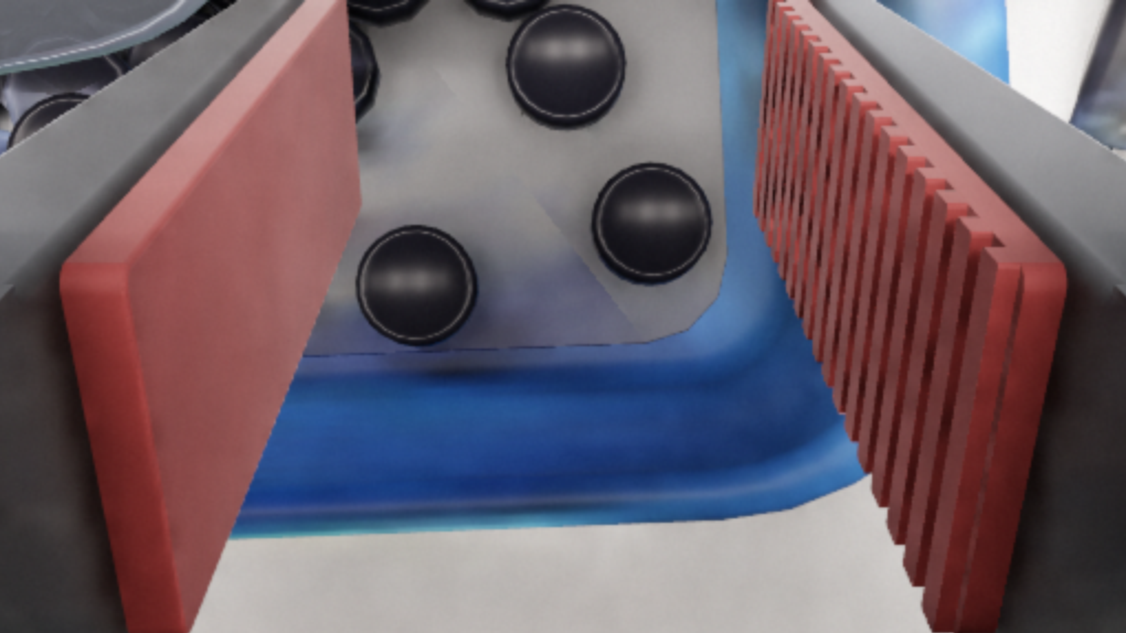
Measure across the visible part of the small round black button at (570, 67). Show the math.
True size ≈ 1.6 cm
Endpoints: (506, 67), (624, 67)
Size in the image = 624 − 506 = 118 px
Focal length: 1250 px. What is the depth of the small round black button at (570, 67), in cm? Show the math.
Depth = focal length × true size ÷ size in the image = 1250 × 1.6 ÷ 118 = 16.9 cm
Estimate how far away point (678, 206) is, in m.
0.170
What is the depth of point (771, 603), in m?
0.176
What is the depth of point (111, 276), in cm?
5.7
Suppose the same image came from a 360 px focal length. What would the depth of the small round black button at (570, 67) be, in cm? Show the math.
Depth = focal length × true size ÷ size in the image = 360 × 1.6 ÷ 118 = 4.9 cm
